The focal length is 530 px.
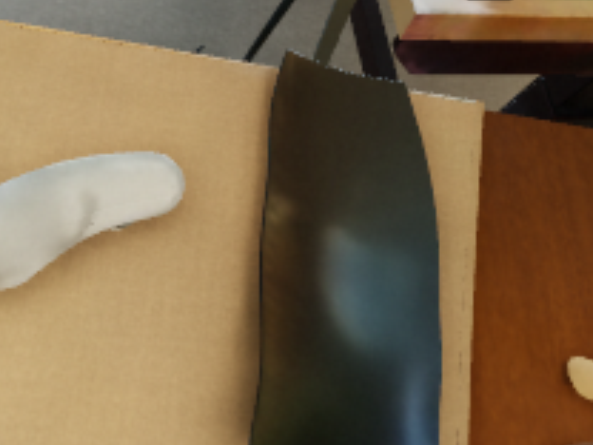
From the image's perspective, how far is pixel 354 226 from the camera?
34.8cm

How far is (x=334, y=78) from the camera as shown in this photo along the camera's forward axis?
375mm

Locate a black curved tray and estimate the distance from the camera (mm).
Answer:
[346, 312], 319 mm

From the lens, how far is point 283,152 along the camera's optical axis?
0.349 m

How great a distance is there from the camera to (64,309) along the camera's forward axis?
0.286 metres

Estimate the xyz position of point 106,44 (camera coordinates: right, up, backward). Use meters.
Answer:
(-0.138, 0.126, -0.357)

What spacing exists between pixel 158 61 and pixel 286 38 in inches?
43.38

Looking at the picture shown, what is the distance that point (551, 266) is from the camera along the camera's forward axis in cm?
39.4

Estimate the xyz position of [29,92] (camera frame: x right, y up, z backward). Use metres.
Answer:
(-0.179, 0.086, -0.327)

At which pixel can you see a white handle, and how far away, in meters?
(35, 209), 0.252 meters

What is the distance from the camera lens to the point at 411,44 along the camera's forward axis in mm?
449

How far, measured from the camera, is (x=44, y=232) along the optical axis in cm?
25.5

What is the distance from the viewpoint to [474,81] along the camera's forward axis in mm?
1523
